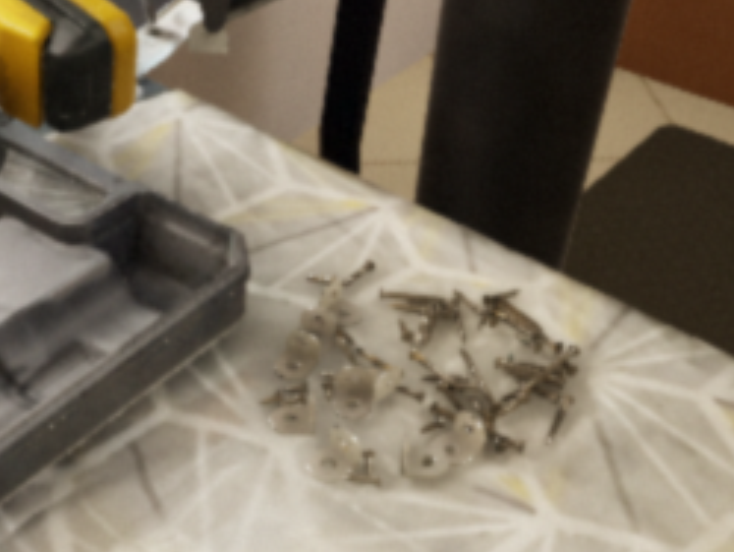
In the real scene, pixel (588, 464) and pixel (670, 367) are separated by 7.5 centimetres, point to point.
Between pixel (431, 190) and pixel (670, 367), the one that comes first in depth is pixel (670, 367).
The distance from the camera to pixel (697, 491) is 43.2 centimetres.
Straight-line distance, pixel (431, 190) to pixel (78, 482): 50.5 centimetres.
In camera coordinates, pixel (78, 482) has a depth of 40.5 centimetres.
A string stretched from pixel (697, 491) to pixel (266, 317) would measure 19.3 centimetres.
